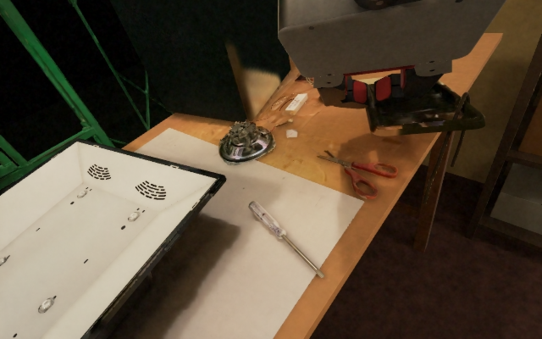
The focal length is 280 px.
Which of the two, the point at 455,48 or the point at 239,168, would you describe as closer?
the point at 455,48

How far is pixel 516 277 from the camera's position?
46.03 inches

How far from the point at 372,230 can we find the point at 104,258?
1.210ft

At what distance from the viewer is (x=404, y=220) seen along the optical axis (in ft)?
4.847

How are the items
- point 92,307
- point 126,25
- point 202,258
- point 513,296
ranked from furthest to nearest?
point 513,296, point 126,25, point 202,258, point 92,307

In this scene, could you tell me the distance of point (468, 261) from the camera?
4.124 ft

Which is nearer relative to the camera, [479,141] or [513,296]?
[513,296]

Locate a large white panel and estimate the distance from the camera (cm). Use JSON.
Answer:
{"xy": [63, 246], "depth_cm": 42.9}

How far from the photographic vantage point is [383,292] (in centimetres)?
123.7

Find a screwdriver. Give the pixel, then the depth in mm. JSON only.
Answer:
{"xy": [268, 219], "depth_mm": 421}

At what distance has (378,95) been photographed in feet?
1.509

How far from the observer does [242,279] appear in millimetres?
377

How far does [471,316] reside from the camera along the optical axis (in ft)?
3.617

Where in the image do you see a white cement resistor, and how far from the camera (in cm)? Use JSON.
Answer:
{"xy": [293, 111], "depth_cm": 65.2}

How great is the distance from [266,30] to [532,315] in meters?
1.374

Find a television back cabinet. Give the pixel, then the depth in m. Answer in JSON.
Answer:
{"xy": [127, 296], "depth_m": 0.301}

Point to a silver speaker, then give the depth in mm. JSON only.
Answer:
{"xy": [262, 143], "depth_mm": 579}

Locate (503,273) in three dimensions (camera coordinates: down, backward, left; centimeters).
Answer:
(43.4, -119.1, -97.2)

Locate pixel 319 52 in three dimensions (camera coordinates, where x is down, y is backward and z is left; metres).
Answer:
(-0.119, -0.288, -0.049)

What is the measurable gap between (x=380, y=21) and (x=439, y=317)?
4.168 feet

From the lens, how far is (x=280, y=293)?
352mm

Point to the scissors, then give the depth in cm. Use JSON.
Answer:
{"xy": [367, 166], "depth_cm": 47.3}

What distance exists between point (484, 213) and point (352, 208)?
48.09 inches
